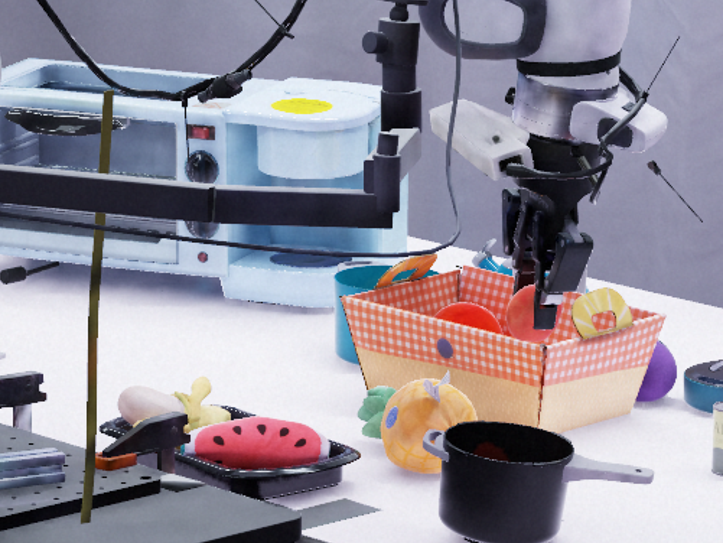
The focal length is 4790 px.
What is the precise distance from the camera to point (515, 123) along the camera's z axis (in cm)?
412.4

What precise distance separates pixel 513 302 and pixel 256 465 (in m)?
0.298

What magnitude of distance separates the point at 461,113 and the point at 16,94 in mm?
1002

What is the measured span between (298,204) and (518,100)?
0.510 m

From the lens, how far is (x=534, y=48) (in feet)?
13.377

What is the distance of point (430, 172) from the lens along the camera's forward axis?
5.835 m

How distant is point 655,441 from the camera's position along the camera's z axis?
4.480m

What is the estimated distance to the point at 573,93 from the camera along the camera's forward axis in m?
4.085

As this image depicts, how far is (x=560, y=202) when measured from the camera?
13.537ft

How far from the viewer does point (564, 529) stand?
4188 mm

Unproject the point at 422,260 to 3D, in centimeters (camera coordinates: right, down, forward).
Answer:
(5.9, -1.1, 464.7)

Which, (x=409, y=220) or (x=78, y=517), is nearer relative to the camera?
(x=78, y=517)

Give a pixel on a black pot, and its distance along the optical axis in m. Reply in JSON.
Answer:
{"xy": [484, 474], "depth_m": 4.089}

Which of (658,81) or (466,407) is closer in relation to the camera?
(466,407)

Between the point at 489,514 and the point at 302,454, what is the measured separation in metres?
0.260

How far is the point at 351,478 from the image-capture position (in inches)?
170.95

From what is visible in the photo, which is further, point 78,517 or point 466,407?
point 466,407

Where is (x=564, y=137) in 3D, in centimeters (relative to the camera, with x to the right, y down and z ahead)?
(17.4, -11.4, 409.9)
